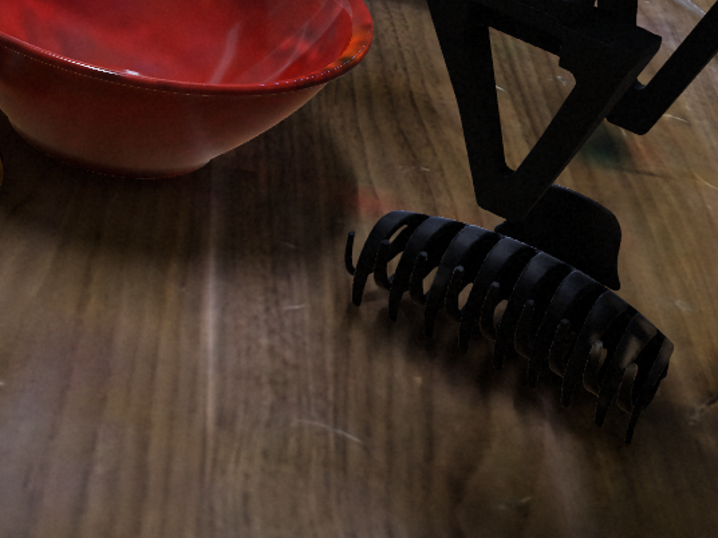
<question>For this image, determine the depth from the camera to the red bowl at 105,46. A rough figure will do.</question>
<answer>89 centimeters</answer>
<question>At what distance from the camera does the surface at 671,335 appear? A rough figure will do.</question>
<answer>82 centimeters</answer>
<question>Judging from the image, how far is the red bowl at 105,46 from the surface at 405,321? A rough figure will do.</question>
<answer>18 centimeters</answer>
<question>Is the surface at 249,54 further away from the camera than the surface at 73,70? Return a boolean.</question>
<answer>true</answer>
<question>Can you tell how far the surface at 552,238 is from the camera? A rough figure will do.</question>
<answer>79 centimeters</answer>
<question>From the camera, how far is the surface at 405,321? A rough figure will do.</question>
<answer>79 centimeters</answer>
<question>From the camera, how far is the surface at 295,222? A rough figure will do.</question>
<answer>83 centimeters</answer>
